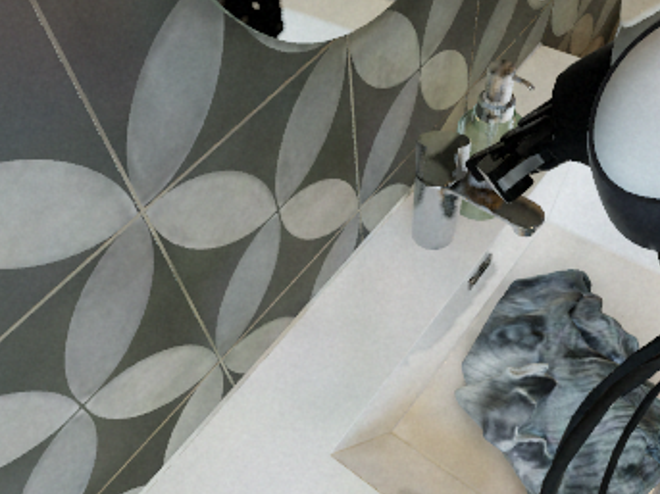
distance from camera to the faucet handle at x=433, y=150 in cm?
59.2
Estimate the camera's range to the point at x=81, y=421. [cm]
45.4
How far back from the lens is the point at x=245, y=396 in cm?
62.9
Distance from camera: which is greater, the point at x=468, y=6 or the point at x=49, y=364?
point at x=468, y=6
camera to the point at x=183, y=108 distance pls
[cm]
39.4
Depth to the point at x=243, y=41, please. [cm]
41.1
